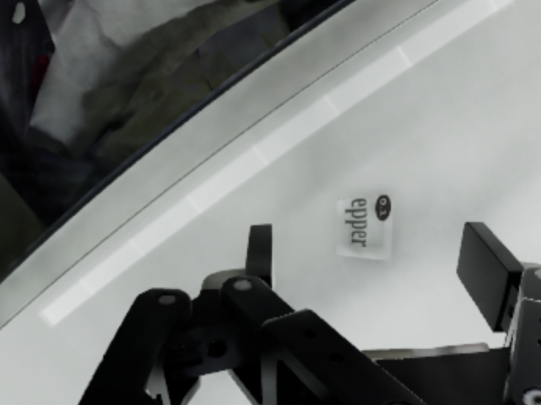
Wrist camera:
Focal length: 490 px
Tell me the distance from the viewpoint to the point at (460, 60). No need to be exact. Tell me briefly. About 0.17m.
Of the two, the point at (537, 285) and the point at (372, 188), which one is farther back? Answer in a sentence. The point at (372, 188) is more distant.
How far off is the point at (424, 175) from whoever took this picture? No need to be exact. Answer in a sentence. That's 0.19m.
